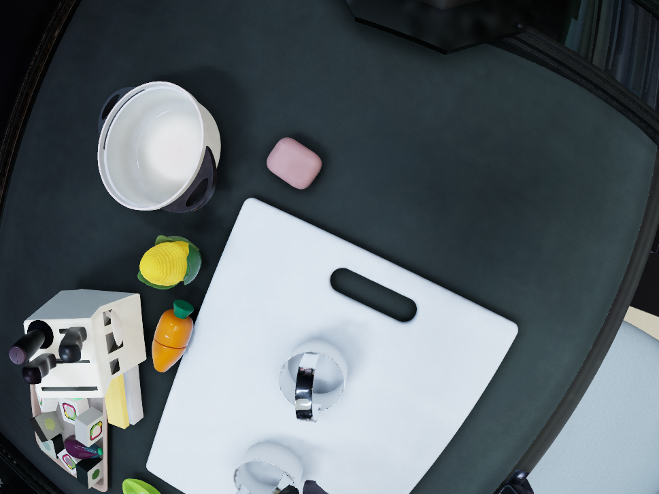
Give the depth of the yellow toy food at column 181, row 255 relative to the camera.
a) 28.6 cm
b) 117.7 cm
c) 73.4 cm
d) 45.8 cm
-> a
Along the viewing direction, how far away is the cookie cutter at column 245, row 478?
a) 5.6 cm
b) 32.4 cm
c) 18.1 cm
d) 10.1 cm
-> b
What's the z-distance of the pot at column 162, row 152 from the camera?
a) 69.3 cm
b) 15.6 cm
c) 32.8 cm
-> c
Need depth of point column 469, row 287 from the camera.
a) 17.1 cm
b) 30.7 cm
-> b
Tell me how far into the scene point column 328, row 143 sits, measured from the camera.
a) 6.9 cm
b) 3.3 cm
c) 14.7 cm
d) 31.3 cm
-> d
